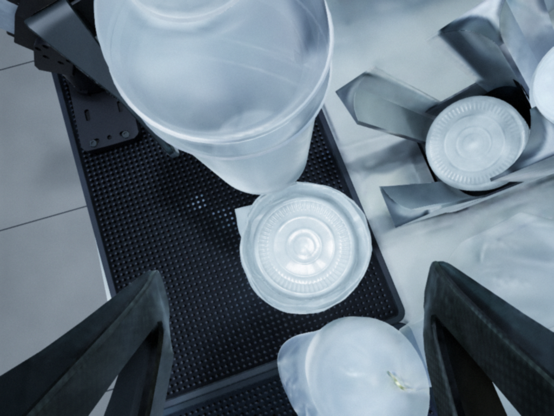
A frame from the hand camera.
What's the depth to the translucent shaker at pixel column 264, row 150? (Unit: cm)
17.4 cm
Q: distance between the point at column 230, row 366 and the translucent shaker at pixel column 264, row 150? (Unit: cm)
34.2 cm
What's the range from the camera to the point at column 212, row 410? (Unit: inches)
17.4 in
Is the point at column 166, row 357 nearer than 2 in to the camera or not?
nope
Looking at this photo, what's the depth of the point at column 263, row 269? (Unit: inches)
14.8 in
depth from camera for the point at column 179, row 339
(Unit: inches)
18.0 in
